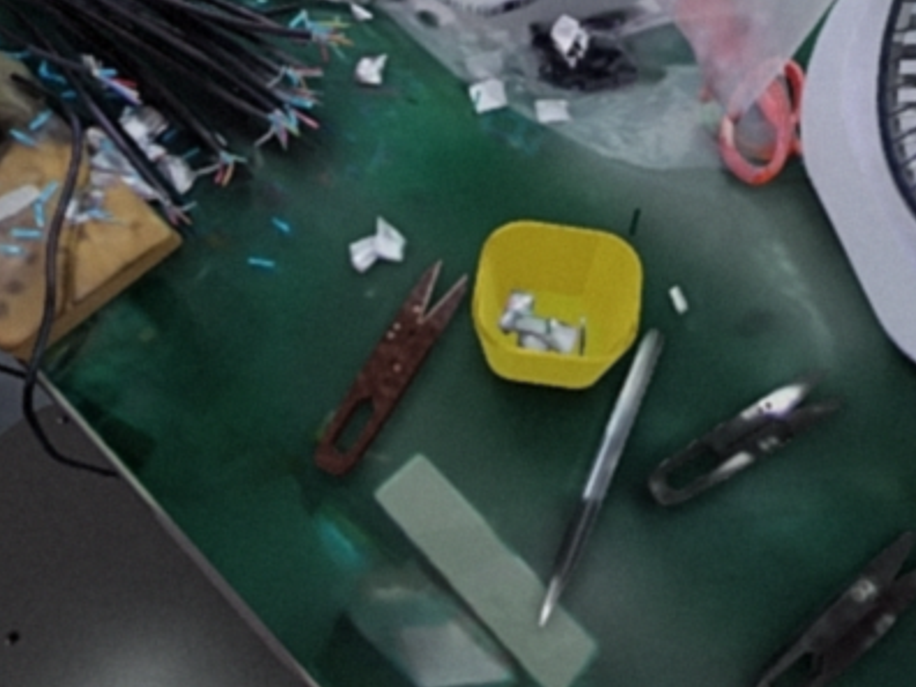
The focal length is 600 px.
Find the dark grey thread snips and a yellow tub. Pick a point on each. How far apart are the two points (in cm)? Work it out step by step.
Dark grey thread snips: at (826, 641), depth ~ 23.2 cm
Yellow tub: at (595, 267), depth ~ 24.9 cm
Gap in the image plane ~ 17.1 cm
Depth gap = 24.9 - 23.2 = 1.7 cm
Straight-line distance = sqrt(gap in the image plane**2 + depth gap**2) = sqrt(17.1**2 + 1.7**2) = 17.2 cm
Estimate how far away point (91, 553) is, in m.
0.585
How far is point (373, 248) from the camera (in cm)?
27.9
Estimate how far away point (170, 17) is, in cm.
27.9
